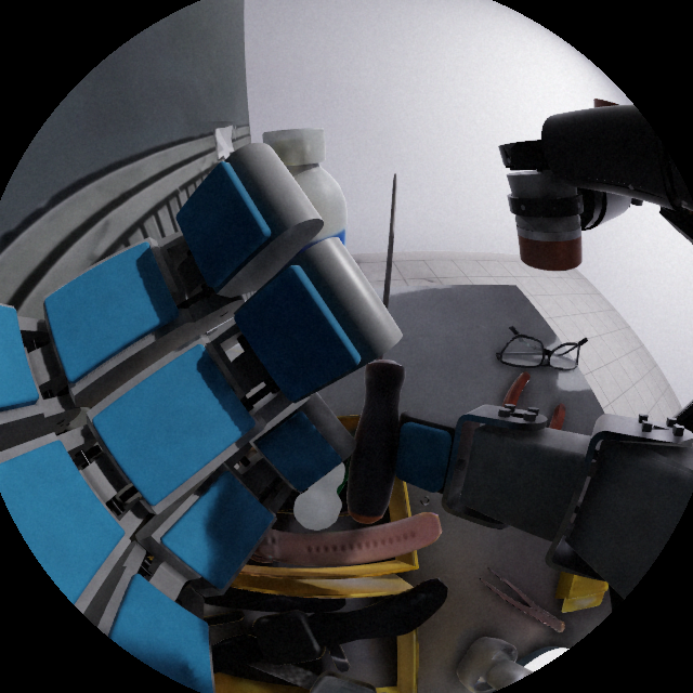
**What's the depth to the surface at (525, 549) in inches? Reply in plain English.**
Relative to the camera, the surface at (525, 549) sits at a depth of 4.7 in.

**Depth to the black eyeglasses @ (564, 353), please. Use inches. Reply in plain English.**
The distance between the lens and the black eyeglasses @ (564, 353) is 9.1 in.

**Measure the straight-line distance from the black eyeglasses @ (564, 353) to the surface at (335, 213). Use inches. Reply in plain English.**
Straight-line distance, the black eyeglasses @ (564, 353) to the surface at (335, 213): 11.6 in.

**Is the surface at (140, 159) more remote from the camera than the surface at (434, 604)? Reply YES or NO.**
YES

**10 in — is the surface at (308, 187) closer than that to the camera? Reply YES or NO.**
YES

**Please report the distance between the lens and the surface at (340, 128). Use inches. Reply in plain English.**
The camera's distance to the surface at (340, 128) comes out to 48.8 in.

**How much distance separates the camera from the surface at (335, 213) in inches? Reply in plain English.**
The range from the camera to the surface at (335, 213) is 5.4 in.

